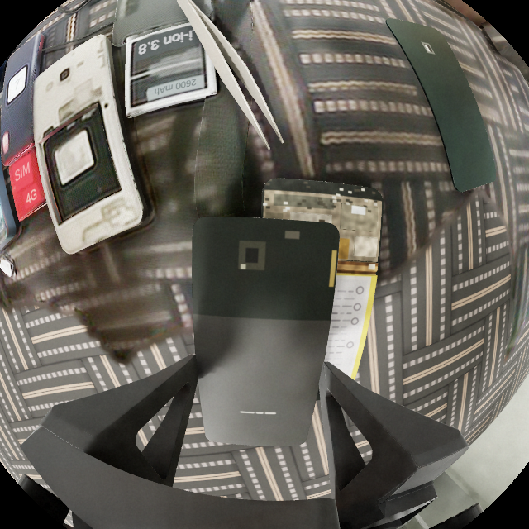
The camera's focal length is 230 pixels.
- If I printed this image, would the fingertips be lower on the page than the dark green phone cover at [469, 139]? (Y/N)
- Y.
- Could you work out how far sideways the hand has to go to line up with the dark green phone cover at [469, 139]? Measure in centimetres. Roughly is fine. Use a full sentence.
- To line the gripper up with the dark green phone cover at [469, 139], it needs to move 16 centimetres to the right.
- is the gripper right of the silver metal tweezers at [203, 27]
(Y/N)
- Y
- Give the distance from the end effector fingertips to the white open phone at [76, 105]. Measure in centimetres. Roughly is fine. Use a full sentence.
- Distance from the claw tips to the white open phone at [76, 105] is estimated at 19 centimetres.
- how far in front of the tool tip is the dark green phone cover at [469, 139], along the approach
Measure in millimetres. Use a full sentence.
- Along the tool axis, the dark green phone cover at [469, 139] sits beyond the tool tip by 43 millimetres.
